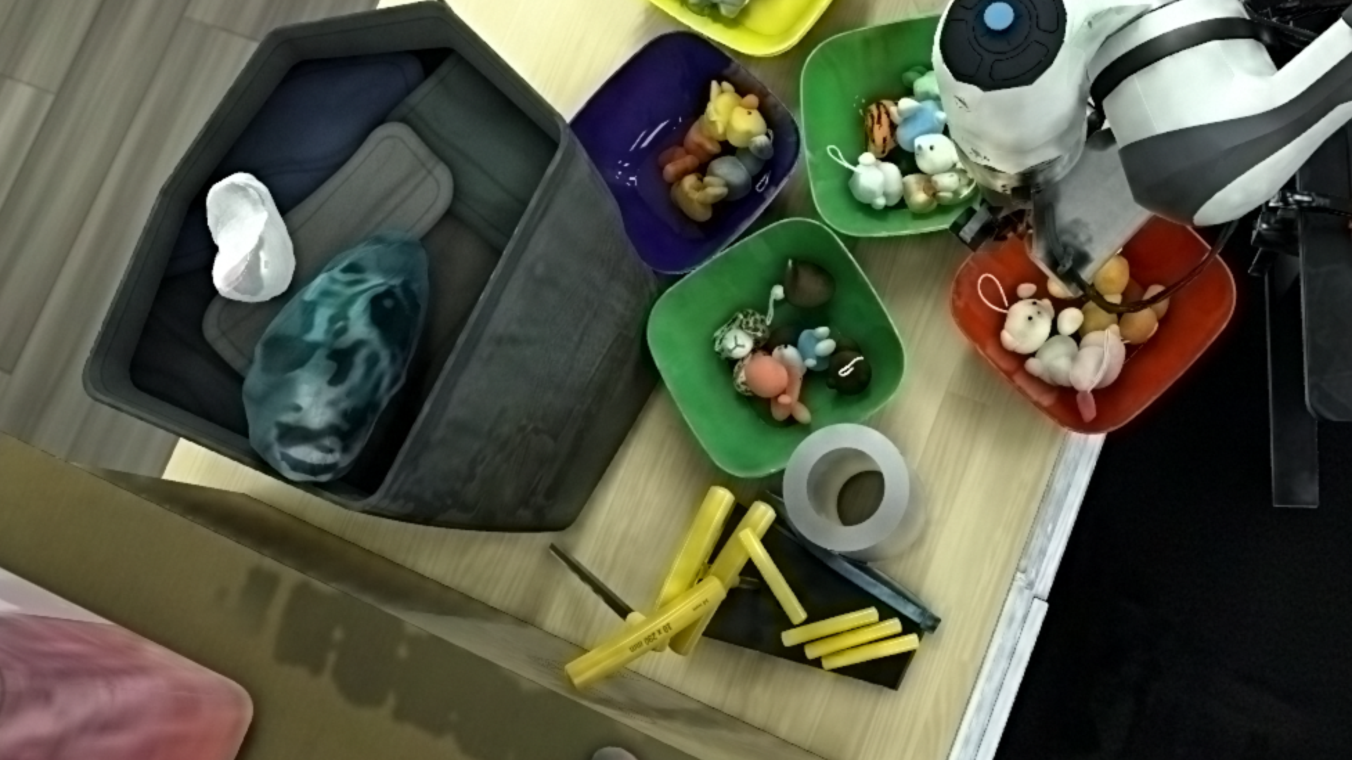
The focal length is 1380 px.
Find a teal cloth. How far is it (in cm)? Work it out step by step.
Location: (310, 404)
Edge pixels: (269, 463), (410, 234)
Apparent size = √((410 − 269)² + (463 − 234)²) = 269 px
True size ≈ 19.9 cm
Depth = focal length × true size / apparent size = 1380 × 19.9 / 269 = 102.1 cm
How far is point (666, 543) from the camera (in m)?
1.259
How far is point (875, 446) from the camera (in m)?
1.082
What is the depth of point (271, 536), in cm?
115.9
